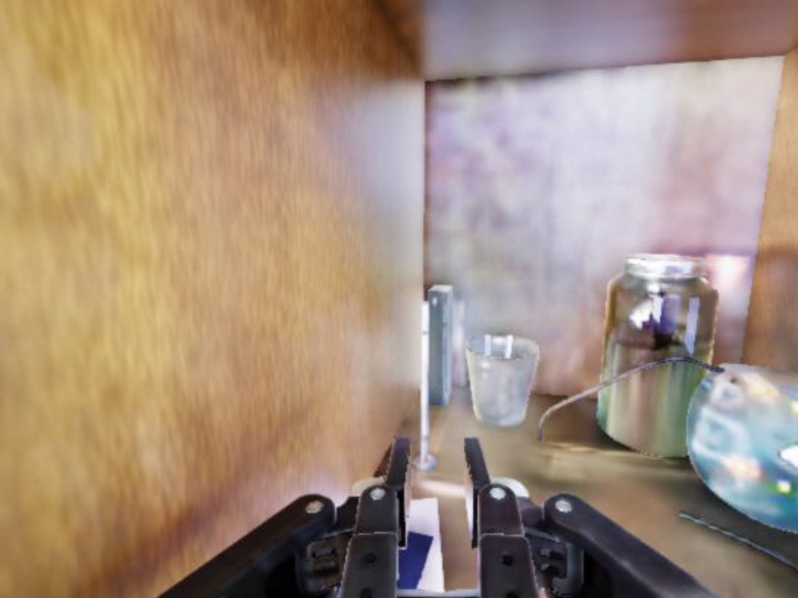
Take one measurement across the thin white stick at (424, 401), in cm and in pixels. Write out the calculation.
True size ≈ 13.9 cm
Edges: (424, 301), (424, 471)
Size in pixels = 471 − 301 = 170 px
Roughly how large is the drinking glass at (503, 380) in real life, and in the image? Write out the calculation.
True size ≈ 9.4 cm
Edges: (503, 335), (503, 427)
Size in pixels = 427 − 335 = 92 px
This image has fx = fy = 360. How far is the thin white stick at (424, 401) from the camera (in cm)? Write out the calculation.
Depth = focal length × true size / size in pixels = 360 × 13.9 / 170 = 29.4 cm
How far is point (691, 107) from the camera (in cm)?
34.9
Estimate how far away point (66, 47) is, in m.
0.079
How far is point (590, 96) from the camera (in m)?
0.364
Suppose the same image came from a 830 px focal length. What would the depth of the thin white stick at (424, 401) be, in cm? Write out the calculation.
Depth = focal length × true size / size in pixels = 830 × 13.9 / 170 = 67.9 cm
